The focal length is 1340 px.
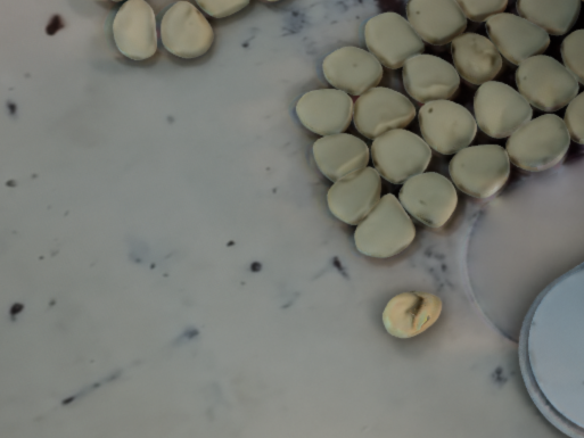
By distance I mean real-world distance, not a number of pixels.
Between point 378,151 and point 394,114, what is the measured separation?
37mm

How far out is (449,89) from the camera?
118.8 cm

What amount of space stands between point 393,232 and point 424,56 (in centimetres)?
16.4

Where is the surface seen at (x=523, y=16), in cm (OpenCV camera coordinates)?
(20.7, -18.1, 119.6)

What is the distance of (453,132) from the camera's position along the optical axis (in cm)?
117.2

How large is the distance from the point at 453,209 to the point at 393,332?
122mm

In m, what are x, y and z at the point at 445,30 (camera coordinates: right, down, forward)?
(0.138, -0.170, 1.202)

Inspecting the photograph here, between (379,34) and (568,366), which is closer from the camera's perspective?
(568,366)

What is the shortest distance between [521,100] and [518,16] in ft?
0.263

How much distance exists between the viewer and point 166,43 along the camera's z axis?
125.9cm

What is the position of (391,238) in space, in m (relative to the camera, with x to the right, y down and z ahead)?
(0.086, 0.017, 1.166)

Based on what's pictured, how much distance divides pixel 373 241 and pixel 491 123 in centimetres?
14.6

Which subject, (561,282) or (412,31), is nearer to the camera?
(561,282)

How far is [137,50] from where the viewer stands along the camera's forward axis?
4.150 ft

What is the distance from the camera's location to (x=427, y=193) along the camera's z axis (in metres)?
1.163

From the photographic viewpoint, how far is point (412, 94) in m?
1.199

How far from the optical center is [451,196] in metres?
1.161

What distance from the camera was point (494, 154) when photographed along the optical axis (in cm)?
116.3

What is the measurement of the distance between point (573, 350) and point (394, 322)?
5.94 inches

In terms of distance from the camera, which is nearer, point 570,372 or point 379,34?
point 570,372

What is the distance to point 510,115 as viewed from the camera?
1.167 metres
